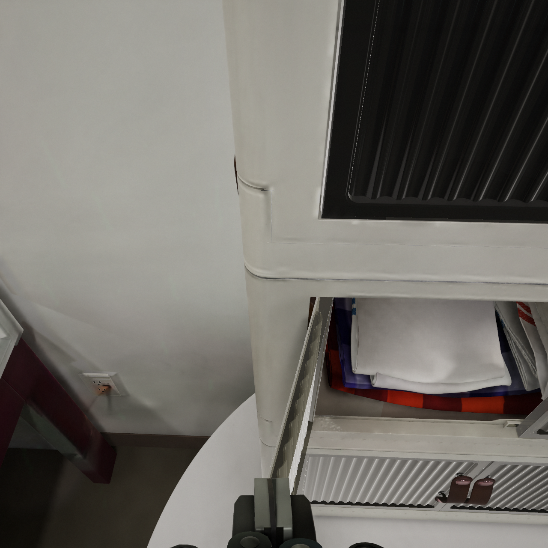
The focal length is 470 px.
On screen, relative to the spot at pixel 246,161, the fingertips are lower.
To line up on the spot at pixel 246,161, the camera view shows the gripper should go up.
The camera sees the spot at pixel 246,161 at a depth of 199mm.
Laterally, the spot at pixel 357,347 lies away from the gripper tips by 79mm right.
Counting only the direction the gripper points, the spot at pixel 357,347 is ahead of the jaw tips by 273mm.
